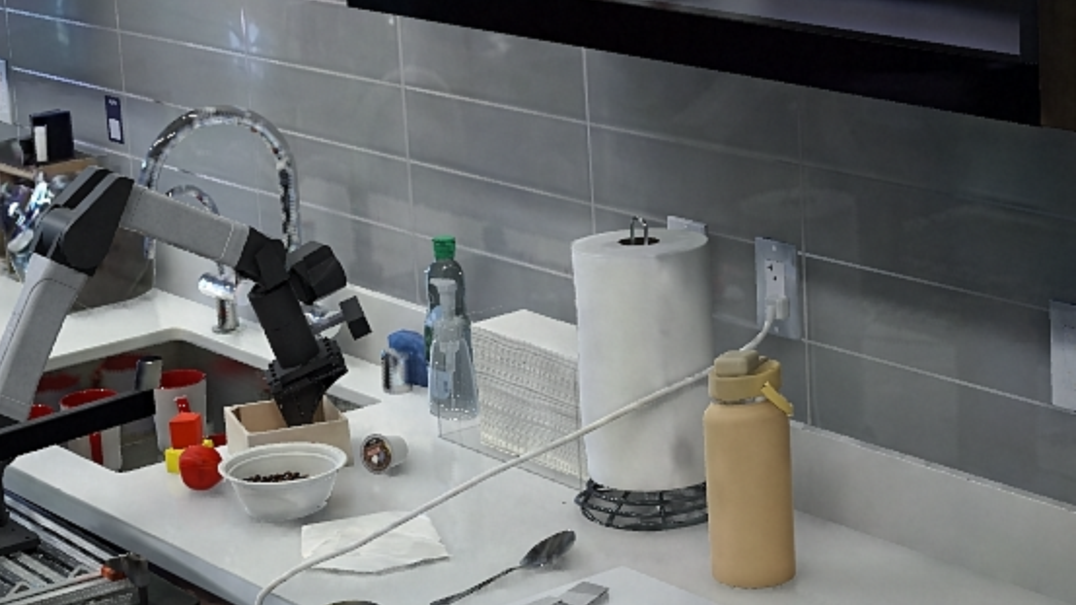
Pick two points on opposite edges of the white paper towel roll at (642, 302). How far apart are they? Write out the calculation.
True size: about 20.0 cm
Opposite edges: (638, 229), (649, 394)
Size in the image = sqrt((649 - 638)^2 + (394 - 229)^2) = 165 px
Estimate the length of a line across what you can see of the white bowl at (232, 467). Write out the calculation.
True size: about 12.4 cm
Opposite edges: (231, 485), (334, 477)
Size in the image = sqrt((334 - 231)^2 + (485 - 477)^2) = 103 px
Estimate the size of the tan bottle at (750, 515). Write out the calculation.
True size: about 20.9 cm
Opposite edges: (745, 399), (754, 587)
Size in the image = sqrt((754 - 745)^2 + (587 - 399)^2) = 188 px
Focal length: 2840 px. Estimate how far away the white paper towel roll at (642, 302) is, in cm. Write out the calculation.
Depth = focal length * true size / size in the image = 2840 * 20.0 / 165 = 344.2 cm
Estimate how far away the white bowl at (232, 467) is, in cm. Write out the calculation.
Depth = focal length * true size / size in the image = 2840 * 12.4 / 103 = 341.9 cm
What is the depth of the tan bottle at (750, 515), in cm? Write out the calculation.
Depth = focal length * true size / size in the image = 2840 * 20.9 / 188 = 315.7 cm
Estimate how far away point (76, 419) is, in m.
3.014
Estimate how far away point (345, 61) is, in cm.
394.6
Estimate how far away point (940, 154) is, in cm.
300.1
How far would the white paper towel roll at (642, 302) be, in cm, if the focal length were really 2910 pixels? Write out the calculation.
Depth = focal length * true size / size in the image = 2910 * 20.0 / 165 = 352.7 cm
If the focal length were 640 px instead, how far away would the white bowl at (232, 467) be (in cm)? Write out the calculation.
Depth = focal length * true size / size in the image = 640 * 12.4 / 103 = 77.0 cm
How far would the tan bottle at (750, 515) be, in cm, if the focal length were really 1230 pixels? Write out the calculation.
Depth = focal length * true size / size in the image = 1230 * 20.9 / 188 = 136.7 cm
